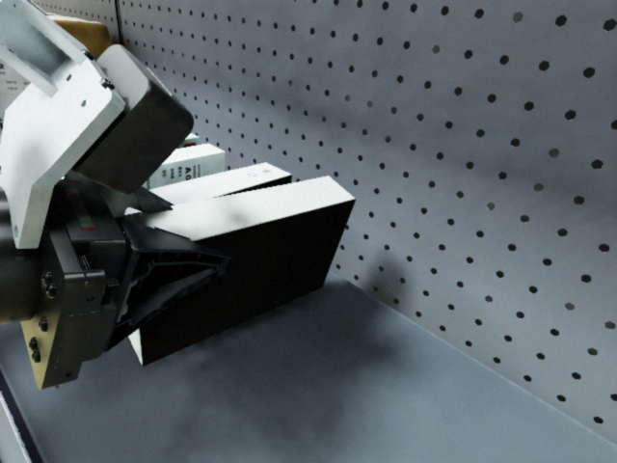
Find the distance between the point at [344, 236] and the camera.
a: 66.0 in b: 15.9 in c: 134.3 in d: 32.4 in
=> b
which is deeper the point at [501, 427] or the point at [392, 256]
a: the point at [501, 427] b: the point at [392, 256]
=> b
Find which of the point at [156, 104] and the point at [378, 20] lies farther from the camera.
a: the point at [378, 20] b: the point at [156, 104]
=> a
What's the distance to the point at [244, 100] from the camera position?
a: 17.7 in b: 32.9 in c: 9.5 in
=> a
